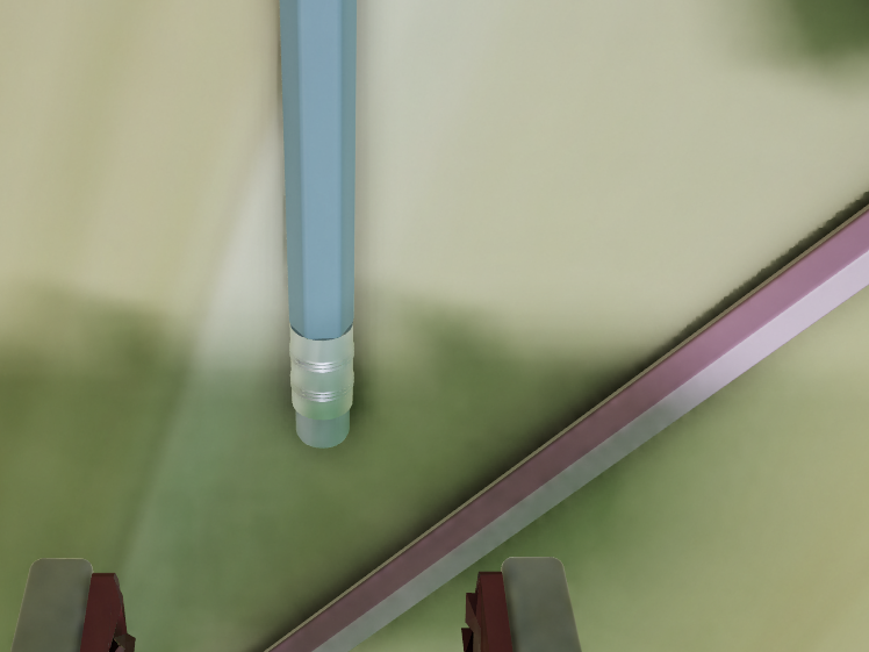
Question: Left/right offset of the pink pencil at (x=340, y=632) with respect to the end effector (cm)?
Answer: 0.6 cm to the right

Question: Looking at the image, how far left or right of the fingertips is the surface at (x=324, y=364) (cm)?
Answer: 0.3 cm to the right

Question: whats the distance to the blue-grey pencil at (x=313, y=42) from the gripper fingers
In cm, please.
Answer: approx. 5.9 cm

